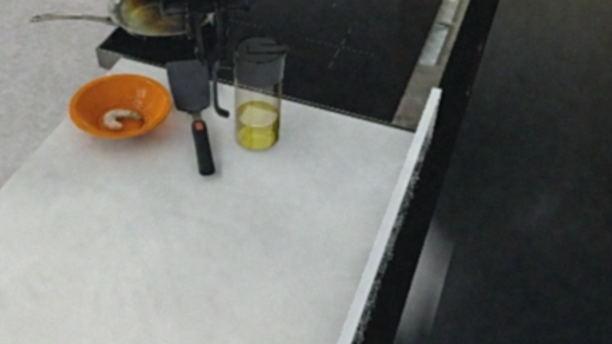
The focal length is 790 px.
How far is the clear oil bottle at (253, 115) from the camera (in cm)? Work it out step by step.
True span ~ 7.3 cm
Opposite edges: (234, 115), (280, 116)
Span in pixels = sqrt((280 - 234)**2 + (116 - 115)**2) = 46 px
Depth = focal length * true span / span in pixels = 790 * 7.3 / 46 = 125.4 cm
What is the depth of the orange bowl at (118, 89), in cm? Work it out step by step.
True span ~ 17.1 cm
Opposite edges: (69, 105), (170, 105)
Span in pixels = 170 - 69 = 101 px
Depth = focal length * true span / span in pixels = 790 * 17.1 / 101 = 133.8 cm
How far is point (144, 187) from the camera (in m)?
1.25
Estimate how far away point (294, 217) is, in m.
1.20
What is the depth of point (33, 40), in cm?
302.4
